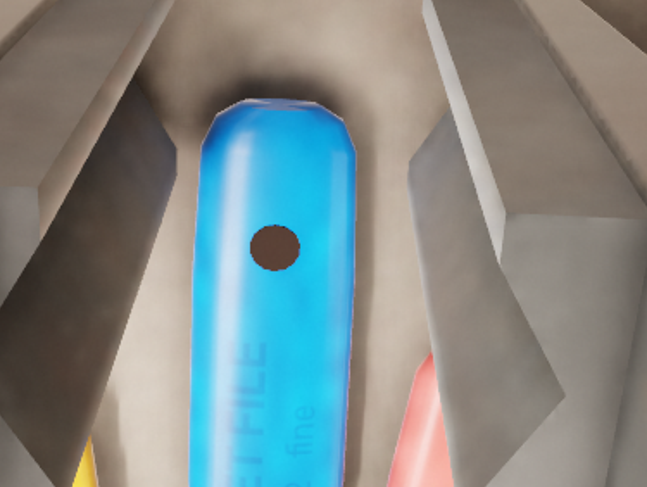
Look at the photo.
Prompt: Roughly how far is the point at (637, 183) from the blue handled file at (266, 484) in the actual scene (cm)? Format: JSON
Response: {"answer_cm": 7.7}

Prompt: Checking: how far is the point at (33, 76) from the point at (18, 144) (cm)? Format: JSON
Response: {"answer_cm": 1.3}

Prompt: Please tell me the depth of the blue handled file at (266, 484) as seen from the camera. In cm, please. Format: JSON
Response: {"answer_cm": 12.8}

